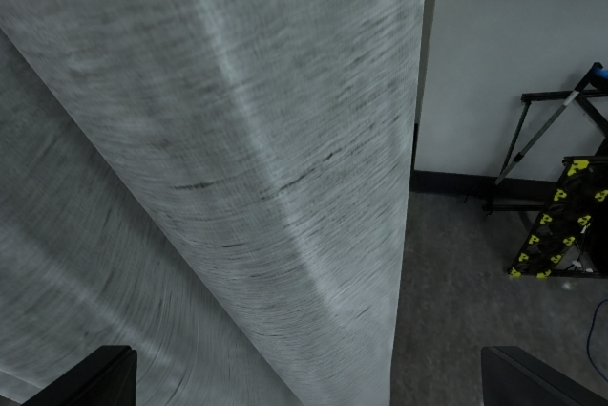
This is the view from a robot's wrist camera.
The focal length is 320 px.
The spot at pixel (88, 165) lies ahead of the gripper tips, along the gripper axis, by 3 inches.
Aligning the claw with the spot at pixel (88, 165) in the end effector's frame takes 4 inches to the left and 2 inches up.
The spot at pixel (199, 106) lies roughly 3 inches from the fingertips.
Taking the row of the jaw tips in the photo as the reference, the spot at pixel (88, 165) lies above it.
